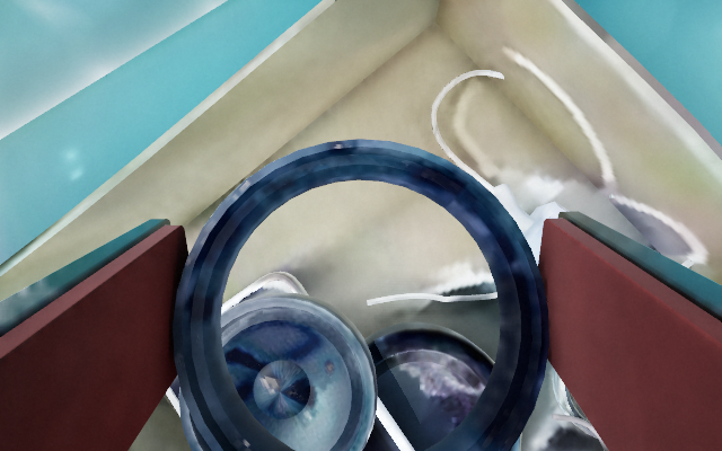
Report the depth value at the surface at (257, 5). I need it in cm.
20.5 centimeters
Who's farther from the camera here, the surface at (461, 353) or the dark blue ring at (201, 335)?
The surface at (461, 353)
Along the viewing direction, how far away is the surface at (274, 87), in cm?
14.4 centimeters
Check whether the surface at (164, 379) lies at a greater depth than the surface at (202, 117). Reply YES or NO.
NO
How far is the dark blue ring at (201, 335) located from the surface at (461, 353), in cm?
12.0 centimeters
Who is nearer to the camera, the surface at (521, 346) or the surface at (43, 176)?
The surface at (521, 346)
